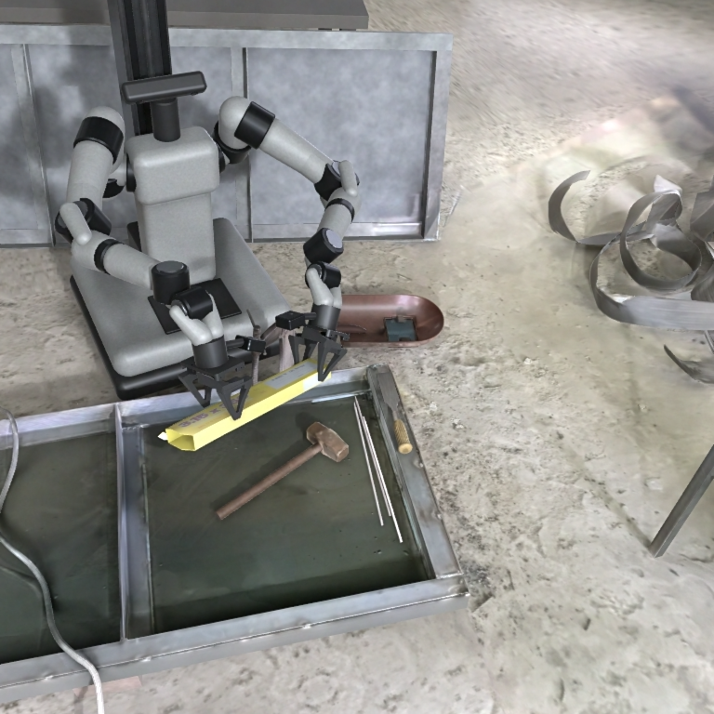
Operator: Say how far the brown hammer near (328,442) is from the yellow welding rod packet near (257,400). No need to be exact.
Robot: ~0.4 m
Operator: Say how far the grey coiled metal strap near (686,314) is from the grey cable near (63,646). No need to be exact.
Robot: ~1.9 m
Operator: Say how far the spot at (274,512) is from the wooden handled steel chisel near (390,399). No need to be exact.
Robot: ~0.4 m
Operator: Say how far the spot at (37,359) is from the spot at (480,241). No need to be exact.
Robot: ~1.4 m
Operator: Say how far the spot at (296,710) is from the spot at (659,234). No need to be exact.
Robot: ~2.0 m
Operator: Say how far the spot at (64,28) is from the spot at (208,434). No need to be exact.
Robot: ~1.4 m
